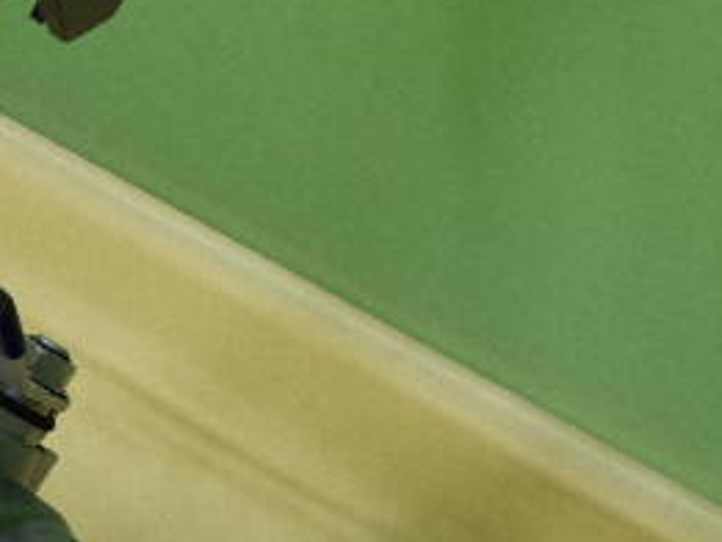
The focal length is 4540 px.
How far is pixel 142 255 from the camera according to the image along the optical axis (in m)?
0.857

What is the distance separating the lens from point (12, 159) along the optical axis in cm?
88.1

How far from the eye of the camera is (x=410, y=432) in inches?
32.23

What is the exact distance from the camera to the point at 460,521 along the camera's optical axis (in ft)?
2.618

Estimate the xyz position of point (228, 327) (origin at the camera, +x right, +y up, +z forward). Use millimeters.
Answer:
(-25, -11, 840)

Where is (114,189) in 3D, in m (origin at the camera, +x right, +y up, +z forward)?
(-0.047, 0.016, 0.875)

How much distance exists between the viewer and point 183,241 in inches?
33.96

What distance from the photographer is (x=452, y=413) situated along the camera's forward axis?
0.825m

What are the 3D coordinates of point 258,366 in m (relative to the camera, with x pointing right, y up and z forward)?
(-0.019, -0.017, 0.831)

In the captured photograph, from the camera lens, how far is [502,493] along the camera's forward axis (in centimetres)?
80.6

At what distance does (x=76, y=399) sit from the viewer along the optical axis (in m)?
0.817

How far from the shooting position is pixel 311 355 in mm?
836
